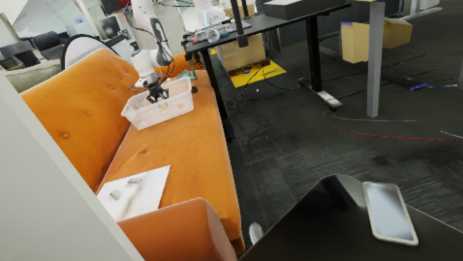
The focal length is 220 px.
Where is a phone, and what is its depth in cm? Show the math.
Pixel: (395, 214)
Endpoints: (375, 182), (397, 243)
Span in the image = √((397 − 375)² + (243 − 182)²) = 65 px
True span ≈ 14.4 cm
Depth = focal length × true span / span in the image = 220 × 14.4 / 65 = 48.7 cm
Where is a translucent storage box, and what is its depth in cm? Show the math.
Pixel: (153, 114)
Endpoints: (126, 117), (190, 92)
Span in the image = √((190 − 126)² + (117 − 92)²) = 69 px
True span ≈ 36.8 cm
Depth = focal length × true span / span in the image = 220 × 36.8 / 69 = 117.3 cm
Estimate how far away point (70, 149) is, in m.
0.911
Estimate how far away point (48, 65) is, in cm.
140.8
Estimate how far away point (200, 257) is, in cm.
46.5
